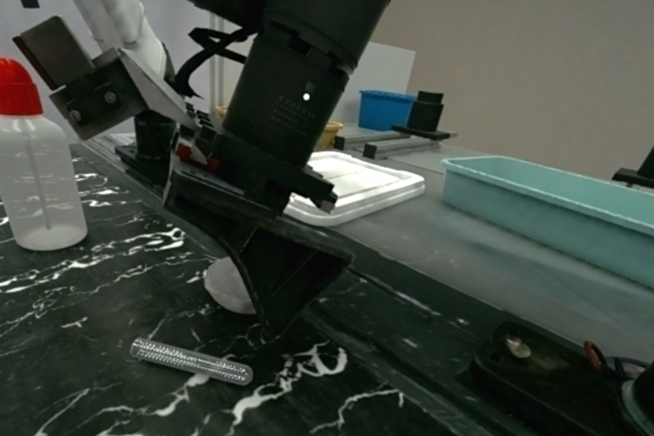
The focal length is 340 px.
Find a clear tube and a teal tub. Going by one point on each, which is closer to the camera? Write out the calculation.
Clear tube: pixel (147, 347), depth ≈ 20.7 cm
Teal tub: pixel (581, 224), depth ≈ 39.7 cm
Comparison: 20.7 < 39.7
Closer: clear tube
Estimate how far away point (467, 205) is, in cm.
51.4
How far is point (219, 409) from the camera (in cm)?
18.9
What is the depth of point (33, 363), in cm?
20.4
